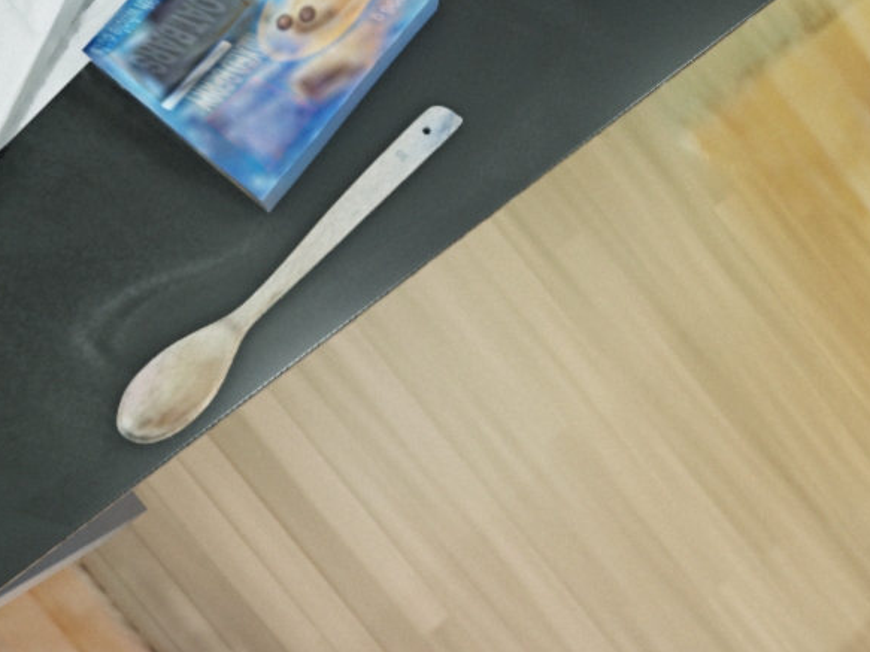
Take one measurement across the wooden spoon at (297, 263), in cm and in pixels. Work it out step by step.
Actual size: about 31.0 cm
Opposite edges: (125, 437), (451, 110)
Apparent size = sqrt((451 - 125)^2 + (437 - 110)^2) = 462 px
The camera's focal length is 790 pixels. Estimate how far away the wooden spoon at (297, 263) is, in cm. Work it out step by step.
Depth = focal length * actual size / apparent size = 790 * 31.0 / 462 = 53.0 cm
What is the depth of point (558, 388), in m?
1.346
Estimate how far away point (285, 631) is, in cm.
122.7
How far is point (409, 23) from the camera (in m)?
0.546
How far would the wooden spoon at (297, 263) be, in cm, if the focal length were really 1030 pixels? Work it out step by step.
Depth = focal length * actual size / apparent size = 1030 * 31.0 / 462 = 69.1 cm
